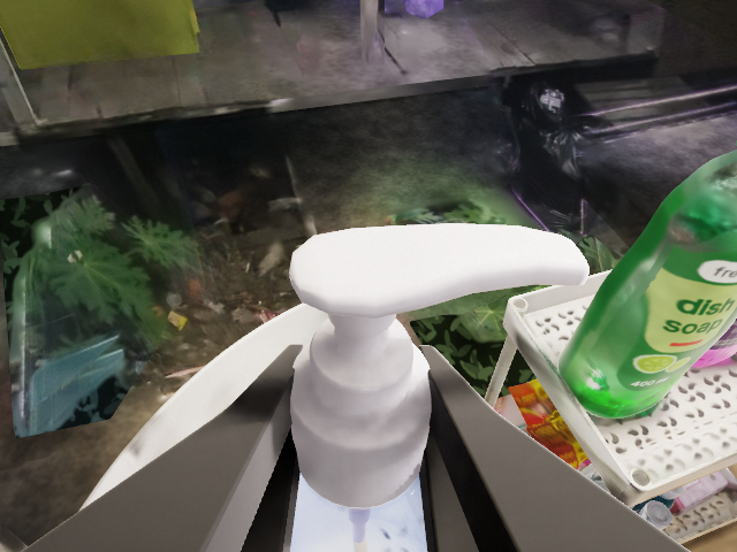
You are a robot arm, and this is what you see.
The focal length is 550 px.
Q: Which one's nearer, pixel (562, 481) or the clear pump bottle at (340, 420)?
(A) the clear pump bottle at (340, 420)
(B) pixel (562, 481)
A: B
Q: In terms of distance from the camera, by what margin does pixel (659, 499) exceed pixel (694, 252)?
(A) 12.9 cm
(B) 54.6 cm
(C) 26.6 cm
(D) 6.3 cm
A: C
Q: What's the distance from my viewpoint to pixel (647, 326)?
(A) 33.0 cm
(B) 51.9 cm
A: A
